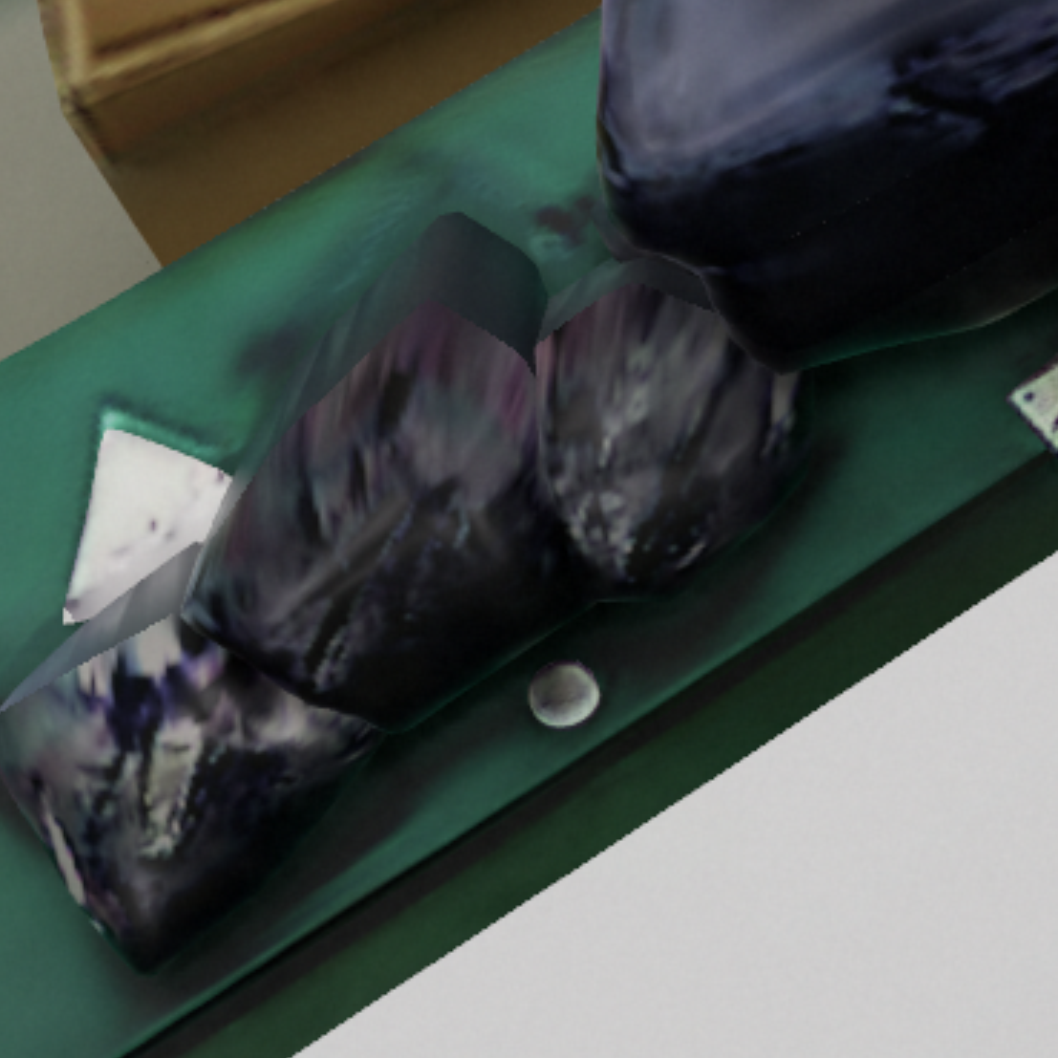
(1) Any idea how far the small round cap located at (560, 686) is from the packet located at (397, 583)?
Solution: 4.4 in
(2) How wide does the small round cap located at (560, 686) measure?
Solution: 1.3 in
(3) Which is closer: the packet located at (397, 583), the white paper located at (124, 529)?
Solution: The packet
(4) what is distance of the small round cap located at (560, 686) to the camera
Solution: 36.4 in
